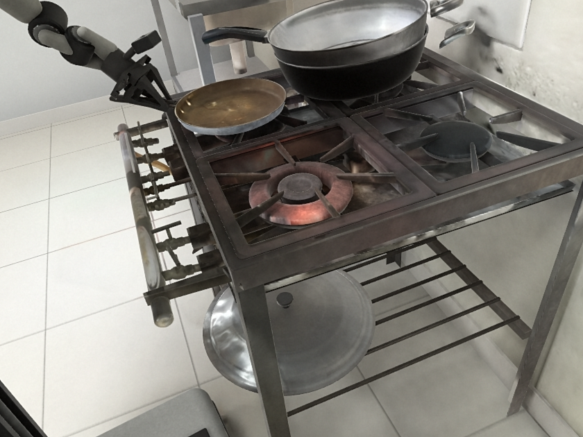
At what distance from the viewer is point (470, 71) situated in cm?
105.0

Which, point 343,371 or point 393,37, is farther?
point 343,371

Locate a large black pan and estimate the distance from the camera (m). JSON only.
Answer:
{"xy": [357, 83], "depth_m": 0.908}

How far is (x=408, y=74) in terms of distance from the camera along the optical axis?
95.1 centimetres

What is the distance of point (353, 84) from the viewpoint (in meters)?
0.909

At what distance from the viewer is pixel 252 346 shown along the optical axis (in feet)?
2.417

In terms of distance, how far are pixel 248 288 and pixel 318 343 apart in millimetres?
464

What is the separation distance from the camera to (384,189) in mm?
926

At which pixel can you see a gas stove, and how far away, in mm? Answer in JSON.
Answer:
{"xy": [179, 154], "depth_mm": 1019}

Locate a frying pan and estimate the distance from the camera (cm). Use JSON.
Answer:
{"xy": [195, 113], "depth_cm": 97.5}

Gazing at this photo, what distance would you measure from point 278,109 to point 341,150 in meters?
0.144

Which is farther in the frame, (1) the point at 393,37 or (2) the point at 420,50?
(2) the point at 420,50

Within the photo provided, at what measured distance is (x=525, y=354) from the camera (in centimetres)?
115.7

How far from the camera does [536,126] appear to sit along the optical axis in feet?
2.855

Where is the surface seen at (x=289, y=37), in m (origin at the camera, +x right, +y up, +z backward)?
(-0.006, 0.408, -1.085)

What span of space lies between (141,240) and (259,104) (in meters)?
0.384

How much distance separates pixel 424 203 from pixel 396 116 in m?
0.297

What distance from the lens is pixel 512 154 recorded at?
975 mm

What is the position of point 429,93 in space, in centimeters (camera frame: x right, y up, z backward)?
(28.0, 25.3, -97.9)

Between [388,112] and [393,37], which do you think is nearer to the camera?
[393,37]
